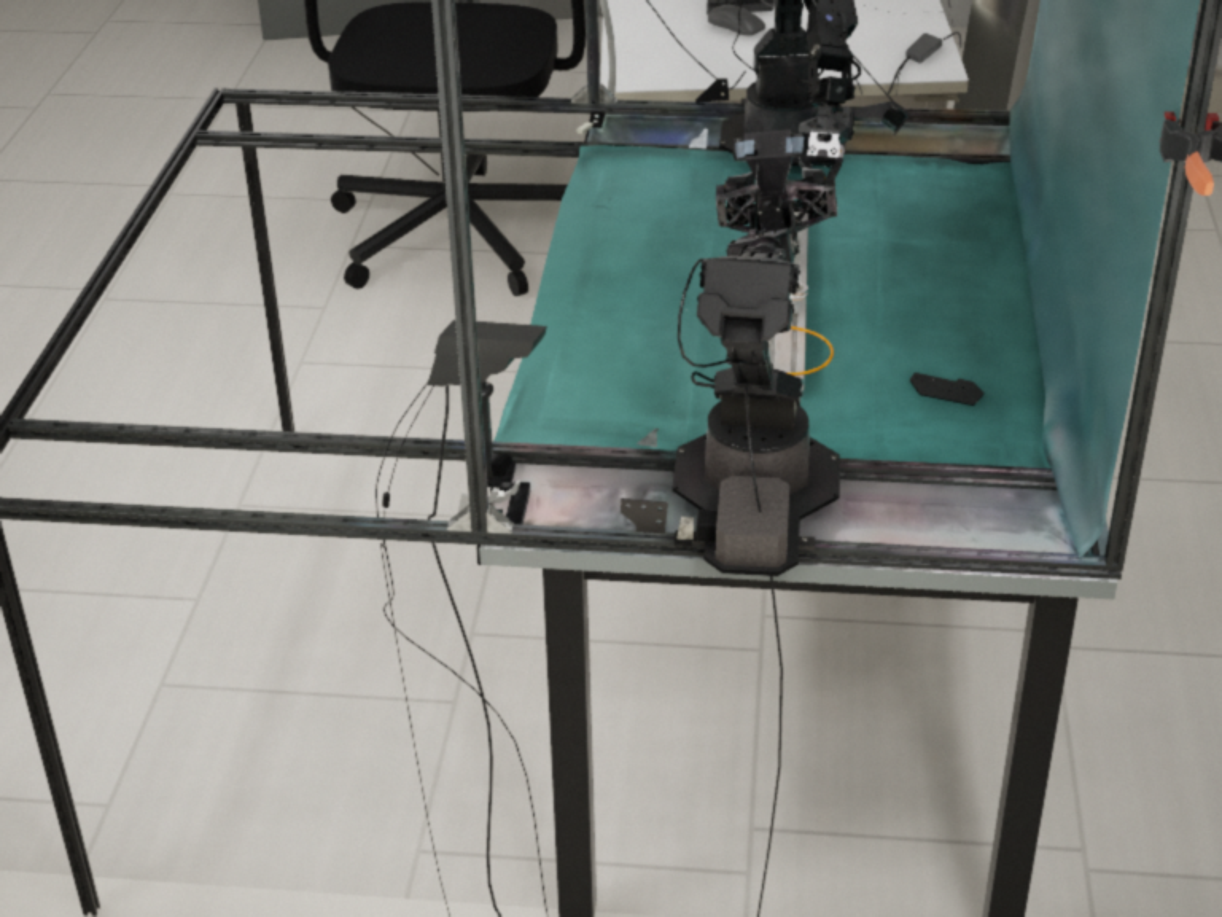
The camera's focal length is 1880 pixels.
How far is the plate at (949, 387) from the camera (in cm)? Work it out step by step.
Physical span ~ 9.9 cm
Edges: (910, 381), (983, 395)
Span in the image = sqrt((983 - 910)**2 + (395 - 381)**2) = 74 px
Distance = focal length * physical span / span in the image = 1880 * 9.9 / 74 = 251.5 cm
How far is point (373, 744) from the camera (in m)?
3.04
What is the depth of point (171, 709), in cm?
311.0
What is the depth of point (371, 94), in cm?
326.6
